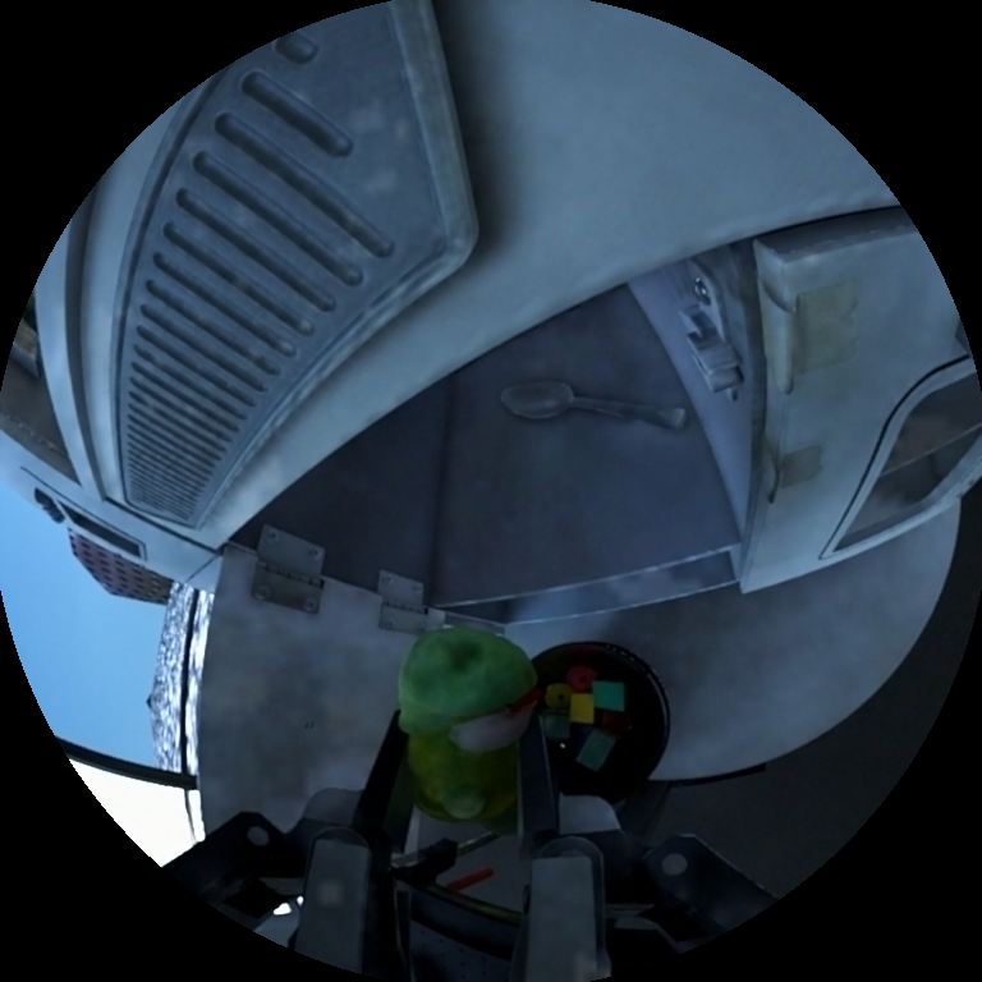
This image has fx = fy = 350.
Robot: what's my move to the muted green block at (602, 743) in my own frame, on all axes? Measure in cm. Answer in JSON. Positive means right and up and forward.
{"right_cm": 11.2, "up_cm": -20.5, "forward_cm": 12.9}
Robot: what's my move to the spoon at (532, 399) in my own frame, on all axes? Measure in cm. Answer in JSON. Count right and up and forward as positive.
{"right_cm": 4.4, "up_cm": 9.6, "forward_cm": 25.3}
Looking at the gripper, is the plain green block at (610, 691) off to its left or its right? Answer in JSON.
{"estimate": "right"}
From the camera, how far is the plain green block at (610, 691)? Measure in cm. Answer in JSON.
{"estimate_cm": 27.9}
